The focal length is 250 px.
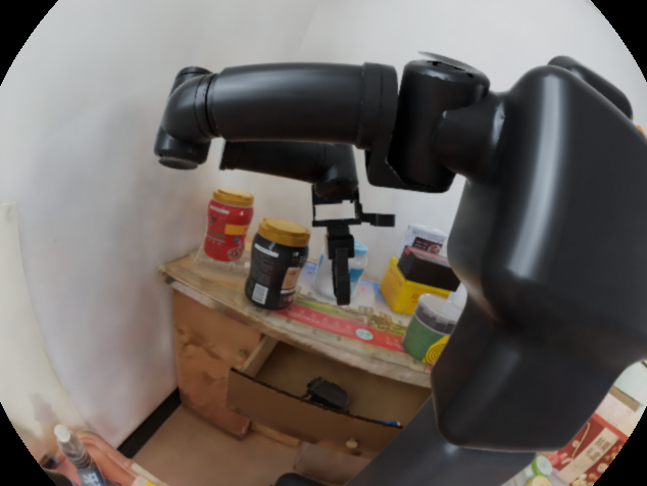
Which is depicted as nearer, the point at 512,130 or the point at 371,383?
the point at 512,130

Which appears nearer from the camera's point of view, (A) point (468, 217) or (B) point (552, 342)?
(B) point (552, 342)

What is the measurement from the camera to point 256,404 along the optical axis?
0.408 m

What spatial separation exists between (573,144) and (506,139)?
6.0cm

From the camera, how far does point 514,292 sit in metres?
0.129

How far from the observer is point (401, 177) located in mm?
245

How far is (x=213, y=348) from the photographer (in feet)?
2.067

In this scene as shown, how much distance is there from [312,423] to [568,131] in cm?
54.7

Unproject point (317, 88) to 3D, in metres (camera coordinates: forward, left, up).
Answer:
(0.182, 0.005, 0.130)

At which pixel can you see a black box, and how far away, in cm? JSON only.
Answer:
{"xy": [411, 274], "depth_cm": 69.7}

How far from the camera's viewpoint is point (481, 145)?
17.5 centimetres

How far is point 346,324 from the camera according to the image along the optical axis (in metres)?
0.613

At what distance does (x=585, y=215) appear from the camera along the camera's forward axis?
0.327 ft

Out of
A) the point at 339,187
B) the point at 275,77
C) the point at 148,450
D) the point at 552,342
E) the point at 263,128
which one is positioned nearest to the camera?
the point at 552,342

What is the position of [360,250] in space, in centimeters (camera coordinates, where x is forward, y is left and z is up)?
(69.9, -10.5, -2.2)

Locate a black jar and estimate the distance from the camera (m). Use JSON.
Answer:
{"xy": [271, 260], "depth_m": 0.526}

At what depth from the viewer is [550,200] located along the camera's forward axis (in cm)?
11.1

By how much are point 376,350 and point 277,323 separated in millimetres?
237

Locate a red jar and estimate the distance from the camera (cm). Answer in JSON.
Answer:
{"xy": [233, 236], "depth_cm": 65.6}

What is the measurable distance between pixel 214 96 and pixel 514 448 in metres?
0.473
